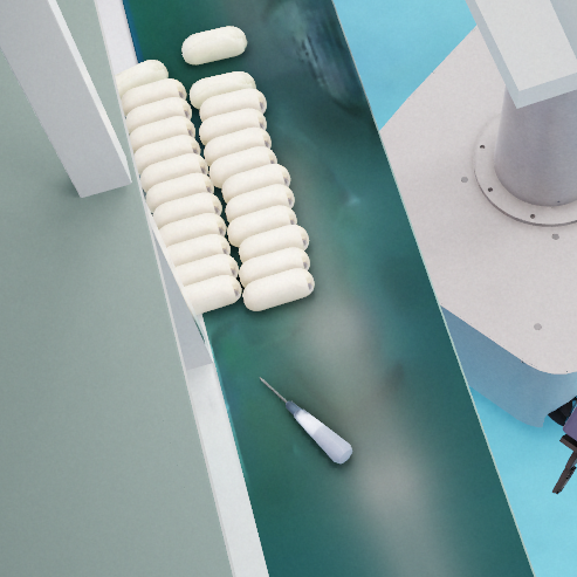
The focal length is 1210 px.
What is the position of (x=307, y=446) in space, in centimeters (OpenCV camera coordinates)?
(2.3, 19.6, 149.1)

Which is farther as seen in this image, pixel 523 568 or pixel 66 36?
pixel 523 568

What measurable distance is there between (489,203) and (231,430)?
2.557 ft

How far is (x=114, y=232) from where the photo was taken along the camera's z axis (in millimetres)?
1127

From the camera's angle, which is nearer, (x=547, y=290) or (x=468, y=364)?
(x=547, y=290)

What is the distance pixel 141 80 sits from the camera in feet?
5.623

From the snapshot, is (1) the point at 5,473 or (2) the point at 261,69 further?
(2) the point at 261,69

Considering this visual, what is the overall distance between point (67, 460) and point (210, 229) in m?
0.614

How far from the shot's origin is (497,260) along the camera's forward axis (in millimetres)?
2034

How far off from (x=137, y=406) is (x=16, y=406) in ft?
0.358

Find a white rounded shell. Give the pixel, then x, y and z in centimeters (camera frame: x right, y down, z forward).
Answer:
(228, 40), at (-8.5, -35.4, 172.6)

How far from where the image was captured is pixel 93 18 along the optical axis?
4.066 feet

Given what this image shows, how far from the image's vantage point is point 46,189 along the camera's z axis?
3.791 feet

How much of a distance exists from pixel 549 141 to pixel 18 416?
3.634 ft

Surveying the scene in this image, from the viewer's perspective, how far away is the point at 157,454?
3.370 feet

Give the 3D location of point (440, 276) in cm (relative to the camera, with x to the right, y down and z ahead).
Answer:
(25.5, -1.9, 203.1)

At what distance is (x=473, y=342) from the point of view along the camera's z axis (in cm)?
203.7

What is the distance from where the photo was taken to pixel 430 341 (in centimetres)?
153.5
